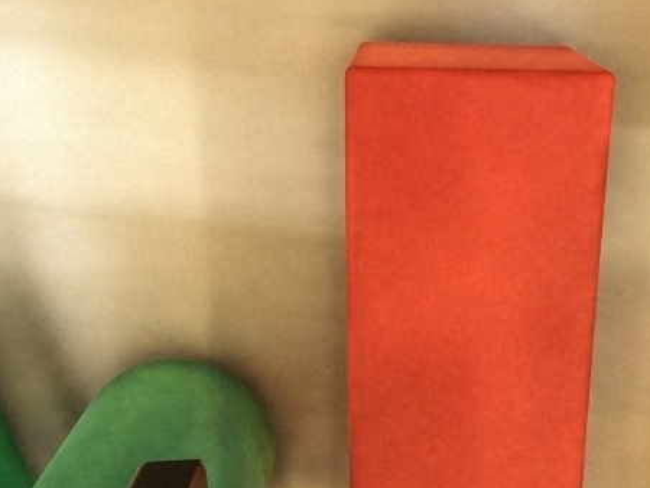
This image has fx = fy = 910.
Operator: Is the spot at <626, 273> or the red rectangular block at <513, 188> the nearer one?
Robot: red rectangular block at <513, 188>
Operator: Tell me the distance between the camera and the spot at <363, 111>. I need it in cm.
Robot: 12.2
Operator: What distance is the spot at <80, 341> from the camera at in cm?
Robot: 17.7
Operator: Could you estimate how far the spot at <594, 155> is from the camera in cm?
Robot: 12.1
